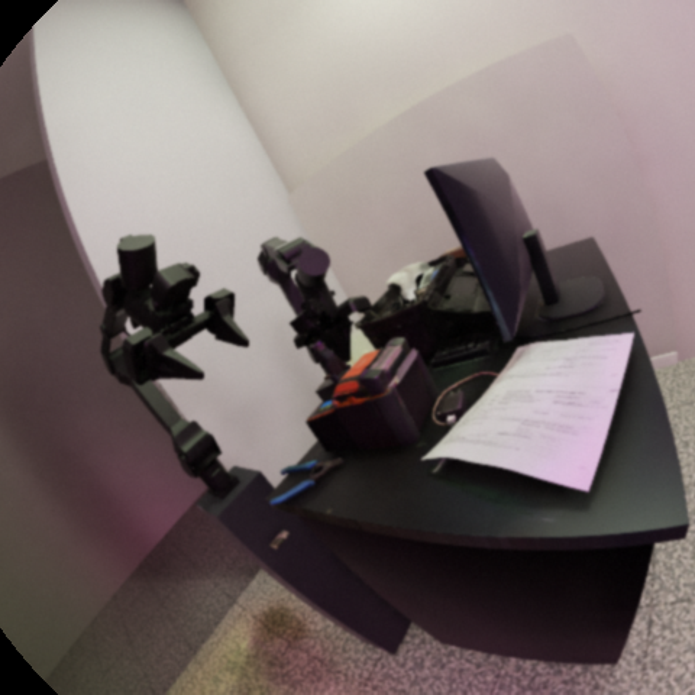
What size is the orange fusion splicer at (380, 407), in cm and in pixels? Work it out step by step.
Actual span ~ 20.6 cm
Opposite edges: (342, 450), (422, 361)
Apparent span = sqrt((422 - 342)**2 + (450 - 361)**2) = 120 px
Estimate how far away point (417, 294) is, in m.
0.844
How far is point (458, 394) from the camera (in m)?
0.515
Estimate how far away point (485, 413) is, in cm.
41.2
